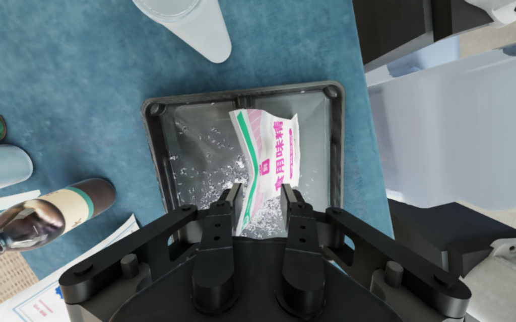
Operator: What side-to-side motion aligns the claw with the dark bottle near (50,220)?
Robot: 0.257 m to the left.
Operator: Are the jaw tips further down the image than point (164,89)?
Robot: Yes.
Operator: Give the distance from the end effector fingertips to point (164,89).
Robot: 0.241 m.
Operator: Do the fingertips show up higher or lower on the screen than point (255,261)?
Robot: Higher.
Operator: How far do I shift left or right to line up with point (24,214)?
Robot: 0.270 m to the left.
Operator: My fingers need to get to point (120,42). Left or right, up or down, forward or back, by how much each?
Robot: 0.209 m to the left; 0.170 m up; 0.156 m forward.
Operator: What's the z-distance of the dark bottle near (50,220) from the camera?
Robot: 0.224 m.
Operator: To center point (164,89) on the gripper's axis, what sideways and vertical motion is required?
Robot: 0.151 m to the left; 0.104 m up.
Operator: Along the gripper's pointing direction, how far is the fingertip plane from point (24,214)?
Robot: 0.042 m.
